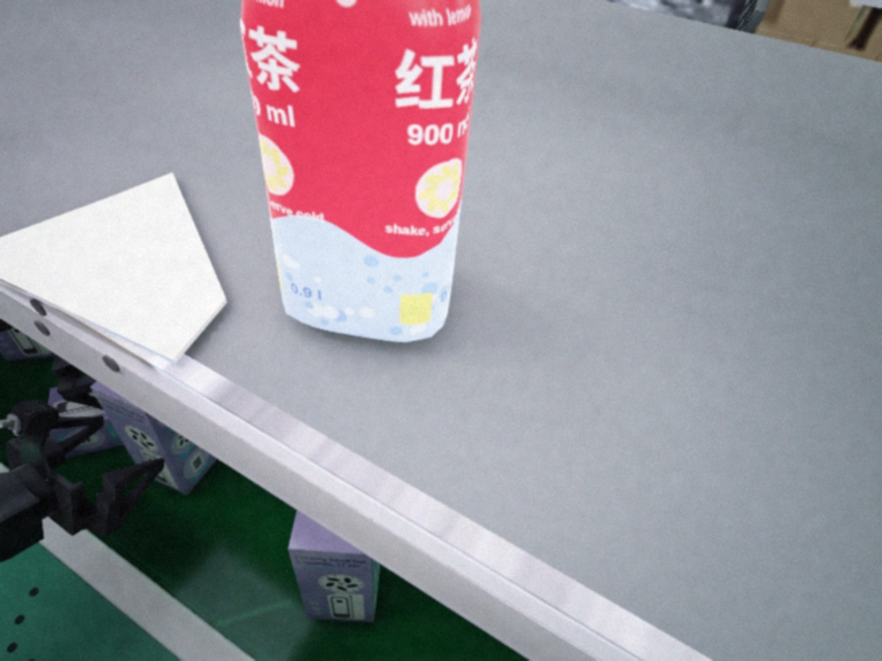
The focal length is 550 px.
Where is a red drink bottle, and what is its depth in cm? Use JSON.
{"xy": [384, 271], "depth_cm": 23.9}
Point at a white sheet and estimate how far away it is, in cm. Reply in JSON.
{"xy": [164, 304], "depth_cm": 27.8}
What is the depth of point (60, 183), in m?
0.359
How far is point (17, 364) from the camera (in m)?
0.900
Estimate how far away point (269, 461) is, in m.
0.255
